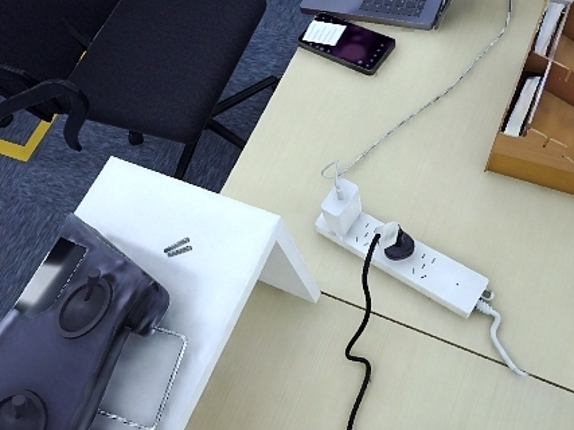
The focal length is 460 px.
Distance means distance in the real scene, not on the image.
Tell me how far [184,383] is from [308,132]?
1.550 ft

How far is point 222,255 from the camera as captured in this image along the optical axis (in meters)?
0.395

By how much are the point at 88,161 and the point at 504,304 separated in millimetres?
1631

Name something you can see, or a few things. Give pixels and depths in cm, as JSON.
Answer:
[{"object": "black plug", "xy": [402, 247], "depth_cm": 57.2}, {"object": "white charger", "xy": [348, 207], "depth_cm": 57.2}, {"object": "white power strip", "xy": [445, 274], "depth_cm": 56.9}, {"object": "black phone", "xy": [321, 42], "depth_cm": 78.8}, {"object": "dark grey gadget", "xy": [78, 321], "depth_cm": 32.9}]

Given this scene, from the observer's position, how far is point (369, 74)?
74.8cm

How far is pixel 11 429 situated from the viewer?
1.000ft

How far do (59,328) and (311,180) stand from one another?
1.432ft

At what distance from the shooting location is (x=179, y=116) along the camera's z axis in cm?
116.6

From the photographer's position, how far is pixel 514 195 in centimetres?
62.0

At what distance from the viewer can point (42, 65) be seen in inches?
52.12

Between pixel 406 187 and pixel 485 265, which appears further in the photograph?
pixel 406 187

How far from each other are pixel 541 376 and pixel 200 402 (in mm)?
407

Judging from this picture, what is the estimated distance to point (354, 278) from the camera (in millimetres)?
618

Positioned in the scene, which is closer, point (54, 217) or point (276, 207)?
point (276, 207)

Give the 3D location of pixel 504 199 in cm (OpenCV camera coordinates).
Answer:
(29.0, -2.1, 62.1)

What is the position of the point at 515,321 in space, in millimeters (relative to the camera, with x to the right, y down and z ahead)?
(272, 127, 555)

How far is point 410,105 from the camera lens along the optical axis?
0.714 metres

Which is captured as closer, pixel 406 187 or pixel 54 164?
pixel 406 187
